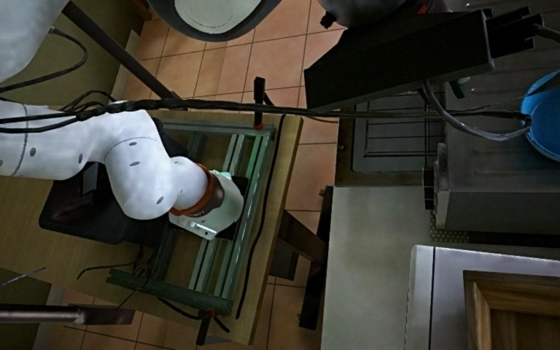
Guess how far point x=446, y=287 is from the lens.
About 378 millimeters.
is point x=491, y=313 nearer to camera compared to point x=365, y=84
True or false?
false
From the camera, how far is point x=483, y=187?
It's about 444 millimeters away.
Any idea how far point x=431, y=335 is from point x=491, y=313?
That's roughly 60 millimeters.
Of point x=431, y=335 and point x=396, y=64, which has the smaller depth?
Looks like point x=396, y=64.
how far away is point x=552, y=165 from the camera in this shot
426 millimeters from the camera.
